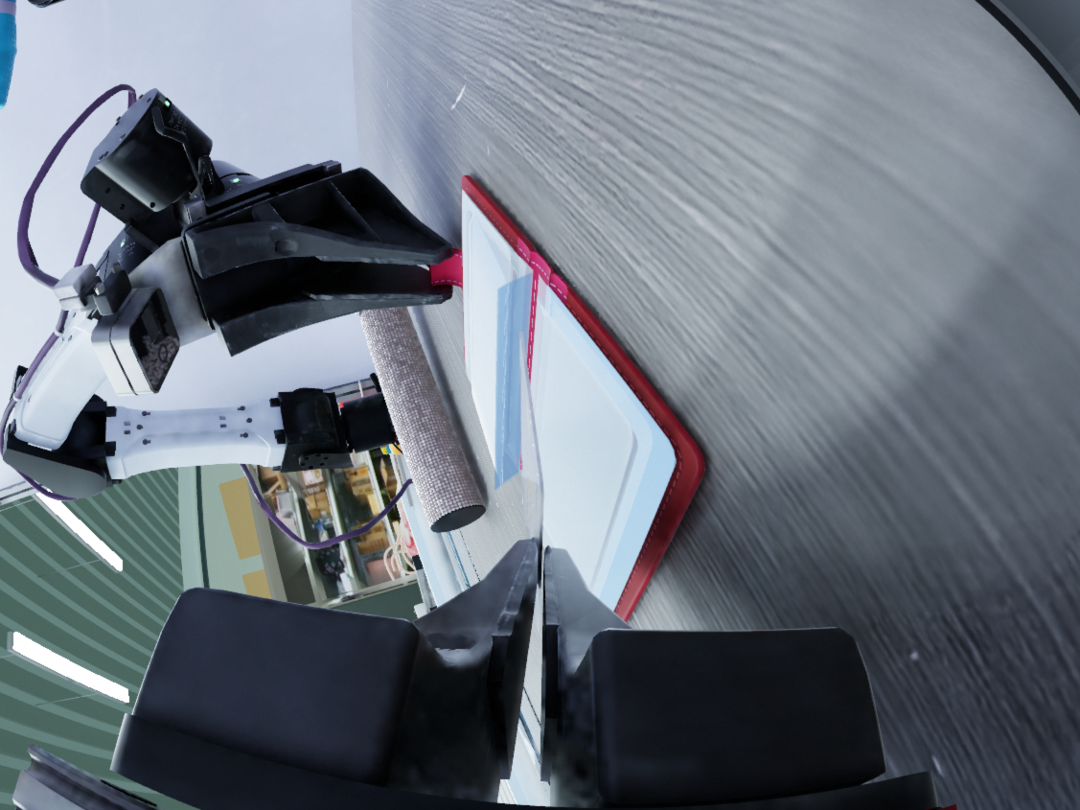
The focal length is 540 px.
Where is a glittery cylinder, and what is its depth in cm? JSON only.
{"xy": [446, 498], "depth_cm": 32.3}
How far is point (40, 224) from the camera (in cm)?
46.7
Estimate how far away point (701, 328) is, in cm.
10.0
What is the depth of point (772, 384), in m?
0.086
